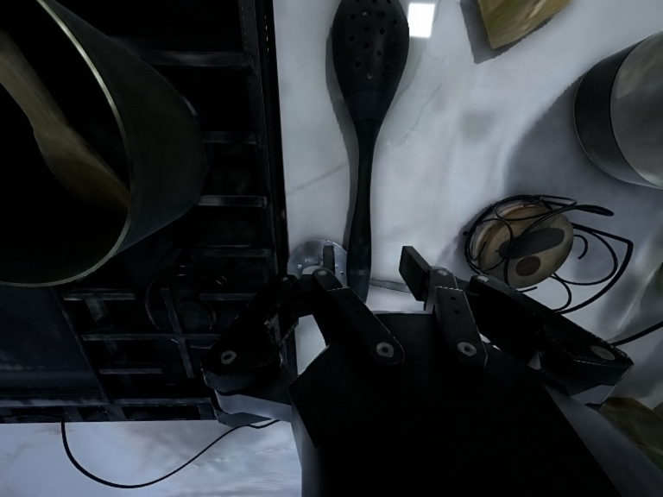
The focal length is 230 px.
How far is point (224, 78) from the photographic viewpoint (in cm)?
24.5

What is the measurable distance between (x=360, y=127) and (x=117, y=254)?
295 mm

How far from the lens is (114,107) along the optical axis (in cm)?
11.2

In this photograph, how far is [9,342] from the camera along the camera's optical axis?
0.304 meters

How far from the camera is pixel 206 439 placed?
17.14 inches

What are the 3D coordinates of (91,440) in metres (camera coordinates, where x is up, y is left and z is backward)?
(-0.353, 0.441, -0.425)

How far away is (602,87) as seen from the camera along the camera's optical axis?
0.212 m

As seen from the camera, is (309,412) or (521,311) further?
(521,311)

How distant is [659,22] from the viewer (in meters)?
0.221

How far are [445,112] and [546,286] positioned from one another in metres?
0.287

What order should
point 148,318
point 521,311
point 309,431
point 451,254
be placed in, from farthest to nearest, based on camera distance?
point 148,318, point 451,254, point 521,311, point 309,431

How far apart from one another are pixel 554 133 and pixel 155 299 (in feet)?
1.768

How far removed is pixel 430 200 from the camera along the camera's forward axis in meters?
0.279

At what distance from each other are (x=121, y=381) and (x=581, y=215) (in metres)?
0.699

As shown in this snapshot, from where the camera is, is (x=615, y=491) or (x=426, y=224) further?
(x=426, y=224)

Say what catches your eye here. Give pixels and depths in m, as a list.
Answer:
- stove grate (236,64): 0.196 m
- wooden cooking spoon (56,145): 0.169 m
- wire basket (507,256): 0.218 m
- thin black power cable (68,453): 0.327 m
- black spoon (373,98): 0.206 m

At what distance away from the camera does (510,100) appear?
24.2 centimetres

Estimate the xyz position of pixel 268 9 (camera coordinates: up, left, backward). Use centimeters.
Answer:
(21.2, 5.6, -20.5)
